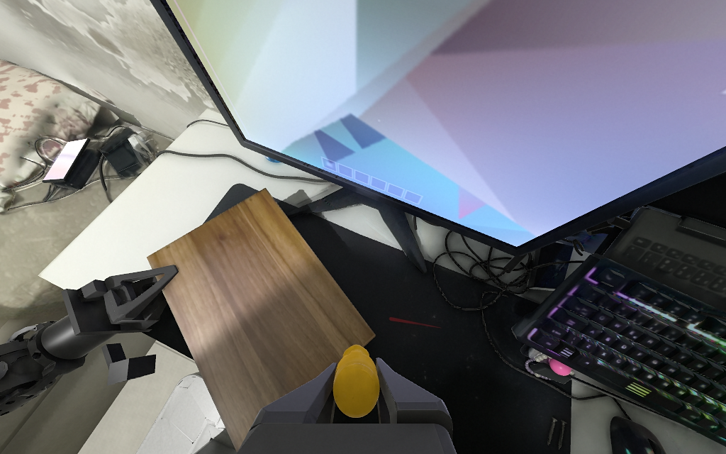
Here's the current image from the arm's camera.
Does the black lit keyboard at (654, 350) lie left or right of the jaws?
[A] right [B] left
[A] right
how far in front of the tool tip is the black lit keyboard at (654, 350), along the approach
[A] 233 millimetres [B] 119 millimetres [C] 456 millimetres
[B] 119 millimetres
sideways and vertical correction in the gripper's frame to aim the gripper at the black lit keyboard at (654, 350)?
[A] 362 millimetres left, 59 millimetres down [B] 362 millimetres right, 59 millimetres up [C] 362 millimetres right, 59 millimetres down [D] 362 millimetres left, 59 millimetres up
[C] 362 millimetres right, 59 millimetres down
